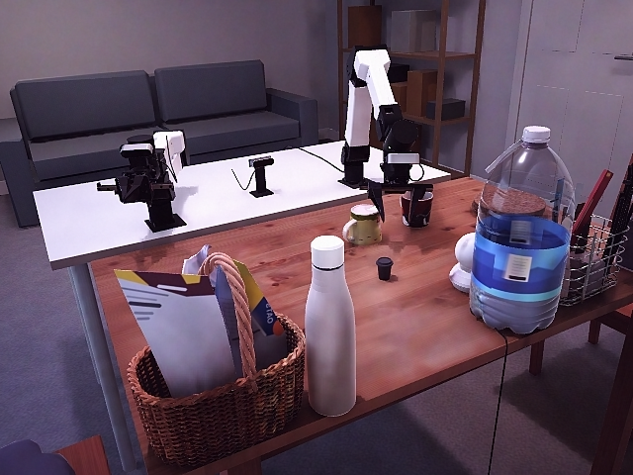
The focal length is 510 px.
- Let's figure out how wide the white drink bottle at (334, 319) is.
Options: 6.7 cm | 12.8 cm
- 6.7 cm
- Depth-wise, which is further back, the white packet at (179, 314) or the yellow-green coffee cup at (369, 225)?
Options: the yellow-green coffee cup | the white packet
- the yellow-green coffee cup
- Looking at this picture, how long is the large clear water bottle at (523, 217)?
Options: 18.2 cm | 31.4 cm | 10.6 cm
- 31.4 cm
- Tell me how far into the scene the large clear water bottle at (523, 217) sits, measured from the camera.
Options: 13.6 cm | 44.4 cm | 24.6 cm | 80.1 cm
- 80.1 cm
